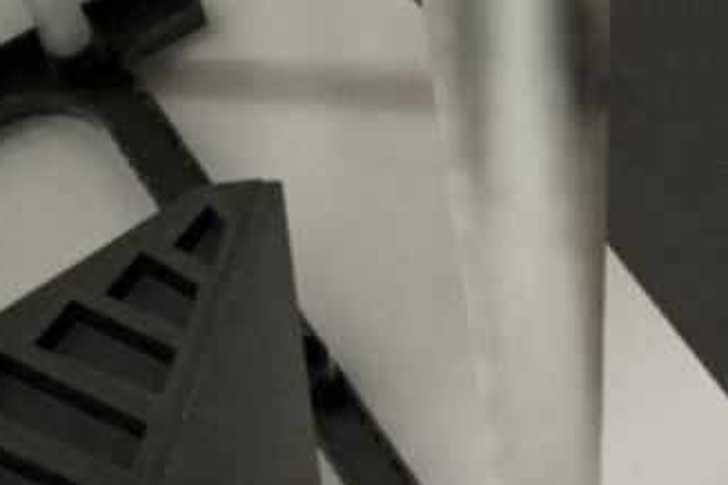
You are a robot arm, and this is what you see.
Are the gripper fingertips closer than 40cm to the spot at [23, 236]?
Yes.
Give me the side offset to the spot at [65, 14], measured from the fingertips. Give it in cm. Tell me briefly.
9.6cm to the left.
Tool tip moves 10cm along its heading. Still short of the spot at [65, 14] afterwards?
Yes.
